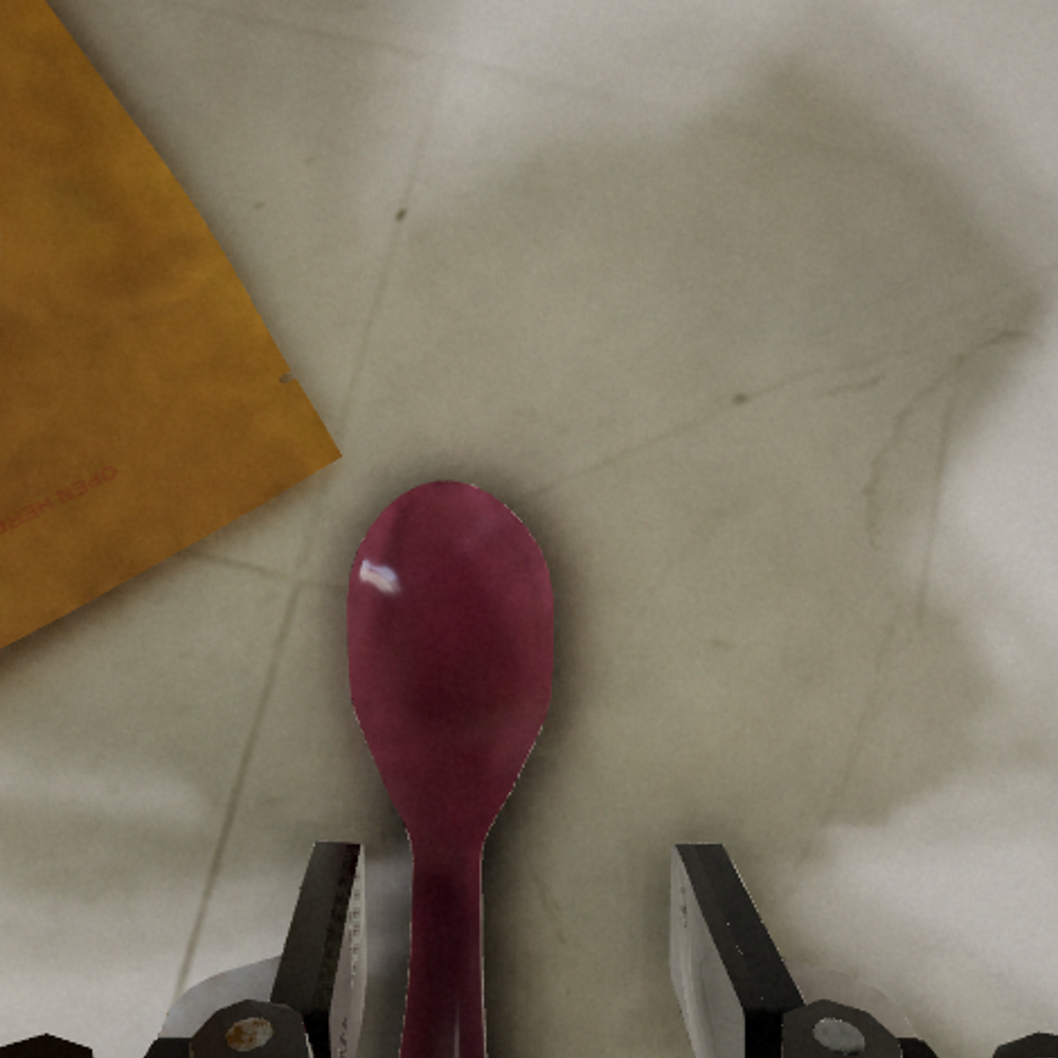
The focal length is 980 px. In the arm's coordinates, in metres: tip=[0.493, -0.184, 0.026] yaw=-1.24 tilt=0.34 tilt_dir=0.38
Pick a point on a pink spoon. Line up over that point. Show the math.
Pink spoon: at (419, 608)
Spot straight below the gripper: (515, 865)
Error right in the picture ≈ -0.016 m
Error up in the picture ≈ 0.043 m
Picture right, in the arm's axes = (cos(yaw), sin(yaw)) = (cos(-1.24), sin(-1.24)) = (0.325, -0.946)
Picture up, in the arm's axes = (-sin(yaw), cos(yaw)) = (0.946, 0.325)
Move = error right × picture right + error up × picture up = -0.016 × (0.325, -0.946) + 0.043 × (0.946, 0.325) = (0.035, 0.029) m
New position = tip + move = (0.493, -0.184) + (0.035, 0.029) = (0.528, -0.155) m
Length of the move = √(0.035² + 0.029²) = 0.045 m
Already lined up (within 0.02 m)? 0.045 ≥ 0.02, so no
